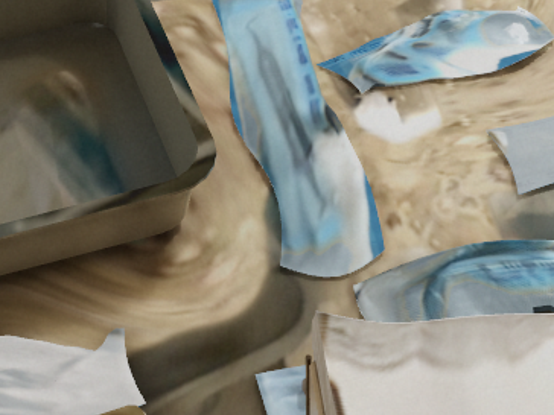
Input: Are the camera and the crumpled blue pouch at [448, 49] separated by more than 60 cm? (yes/no)
Output: Yes.
Input: At what distance from the camera does the metal tray at [67, 60] appear?
Output: 108.6 cm.
Input: Is the separation between the spot at pixel [221, 163] and the camera under 60 cm? (yes/no)
Output: No.
Input: Is the spot at pixel [531, 259] less than 190 cm from the camera? (yes/no)
Output: Yes.
Input: Camera distance of the spot at pixel [324, 110]?
Output: 105.1 cm.
Input: Looking at this photo, what's the depth of the spot at pixel [487, 180]?
Output: 101.2 cm.
Input: How far is it from the metal tray at [67, 60] over to the crumpled blue pouch at [448, 49]?
Output: 23.2 cm.
